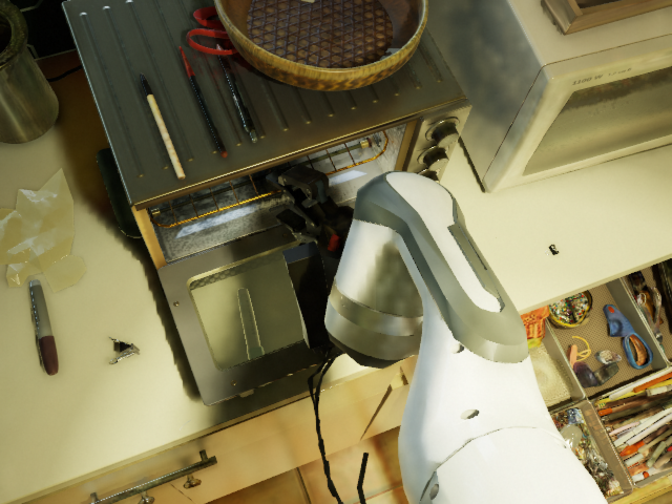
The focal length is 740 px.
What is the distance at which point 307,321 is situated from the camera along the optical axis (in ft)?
2.661

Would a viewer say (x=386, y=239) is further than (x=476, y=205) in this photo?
No

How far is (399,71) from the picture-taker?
0.892m

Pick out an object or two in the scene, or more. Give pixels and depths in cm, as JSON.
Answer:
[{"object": "crumpled plastic wrapper", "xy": [46, 250], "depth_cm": 102.1}]

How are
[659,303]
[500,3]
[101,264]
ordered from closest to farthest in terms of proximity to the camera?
1. [500,3]
2. [101,264]
3. [659,303]

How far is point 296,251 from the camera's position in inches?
30.01

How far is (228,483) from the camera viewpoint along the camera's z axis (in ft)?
5.034

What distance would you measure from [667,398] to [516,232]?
38.6 centimetres

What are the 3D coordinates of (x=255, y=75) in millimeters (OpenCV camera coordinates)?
(-96, -210, 877)

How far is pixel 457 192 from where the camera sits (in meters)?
1.120

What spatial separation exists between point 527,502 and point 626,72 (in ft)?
2.097

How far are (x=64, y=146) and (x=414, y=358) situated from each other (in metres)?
0.620

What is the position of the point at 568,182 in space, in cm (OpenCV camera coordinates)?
(36.0, -10.8, 114.0)

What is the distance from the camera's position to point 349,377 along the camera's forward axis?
3.325ft

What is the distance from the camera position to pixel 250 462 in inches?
54.78

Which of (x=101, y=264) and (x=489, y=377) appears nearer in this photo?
(x=489, y=377)

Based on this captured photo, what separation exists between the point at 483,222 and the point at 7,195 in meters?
0.699

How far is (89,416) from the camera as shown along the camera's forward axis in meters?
0.956
